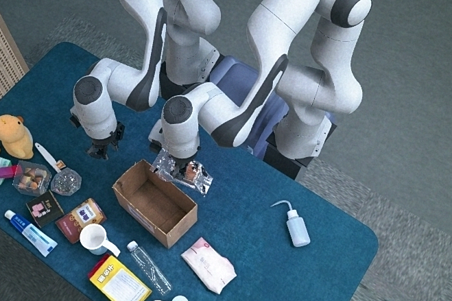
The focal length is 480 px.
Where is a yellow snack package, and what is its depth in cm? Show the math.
Location: (125, 282)
Opposite edges: (107, 296), (130, 271)
Span in the image = sqrt((130 - 107)**2 + (296 - 271)**2) = 34 px
Real span ~ 10.0 cm
Distance = focal length * real span / span in the image = 480 * 10.0 / 34 = 141.2 cm
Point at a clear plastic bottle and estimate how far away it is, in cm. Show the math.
Location: (147, 269)
Opposite edges: (133, 247), (168, 292)
Span in the image = sqrt((168 - 133)**2 + (292 - 247)**2) = 57 px
Real span ~ 17.7 cm
Distance = focal length * real span / span in the image = 480 * 17.7 / 57 = 149.1 cm
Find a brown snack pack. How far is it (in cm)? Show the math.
Location: (68, 222)
Opposite edges: (63, 233), (99, 207)
Span in the image = sqrt((99 - 63)**2 + (233 - 207)**2) = 44 px
Real span ~ 14.0 cm
Distance = focal length * real span / span in the image = 480 * 14.0 / 44 = 152.7 cm
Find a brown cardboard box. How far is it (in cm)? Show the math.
Location: (138, 195)
Opposite edges: (124, 172), (187, 230)
Span in the image = sqrt((187 - 124)**2 + (230 - 172)**2) = 86 px
Real span ~ 27.5 cm
Distance = focal length * real span / span in the image = 480 * 27.5 / 86 = 153.5 cm
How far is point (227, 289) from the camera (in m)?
1.499
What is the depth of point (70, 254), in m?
1.550
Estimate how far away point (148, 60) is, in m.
1.176
